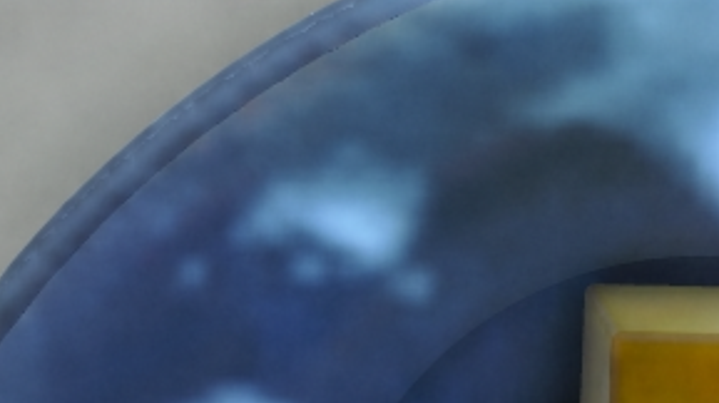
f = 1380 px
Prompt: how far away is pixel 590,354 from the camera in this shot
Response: Approx. 157 mm

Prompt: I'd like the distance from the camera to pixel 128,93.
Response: Approx. 171 mm

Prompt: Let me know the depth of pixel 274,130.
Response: Approx. 126 mm

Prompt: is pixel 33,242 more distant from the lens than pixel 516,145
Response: No

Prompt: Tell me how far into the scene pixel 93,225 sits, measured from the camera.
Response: Approx. 104 mm

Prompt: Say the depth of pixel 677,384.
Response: Approx. 139 mm

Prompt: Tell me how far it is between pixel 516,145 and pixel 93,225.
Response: Approx. 63 mm

